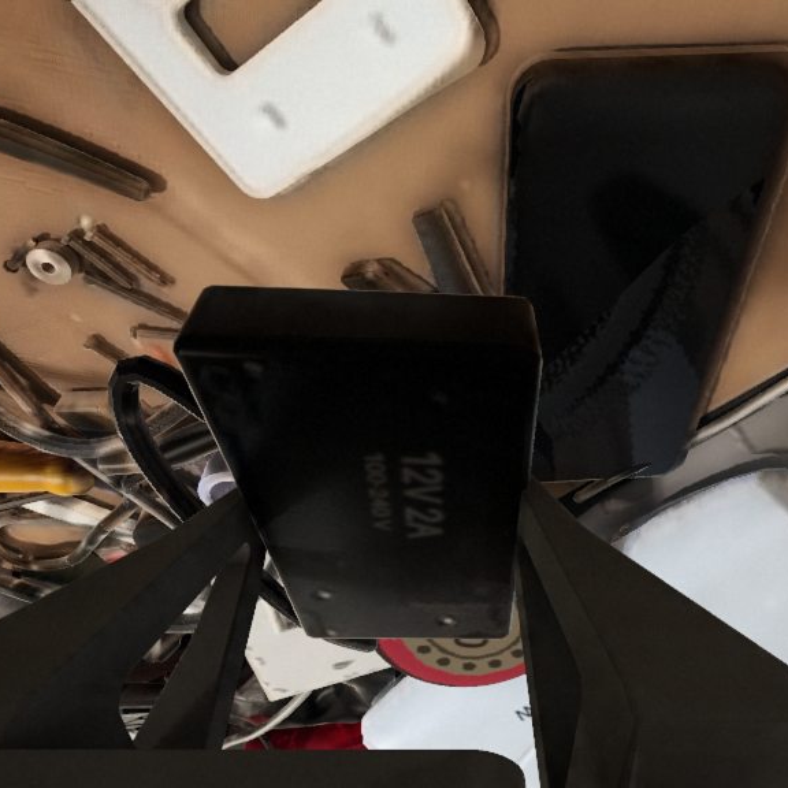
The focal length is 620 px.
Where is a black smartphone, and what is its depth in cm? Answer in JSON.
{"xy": [645, 316], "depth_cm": 20.4}
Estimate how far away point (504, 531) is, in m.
0.128
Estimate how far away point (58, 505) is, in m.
0.276
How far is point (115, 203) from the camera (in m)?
0.191
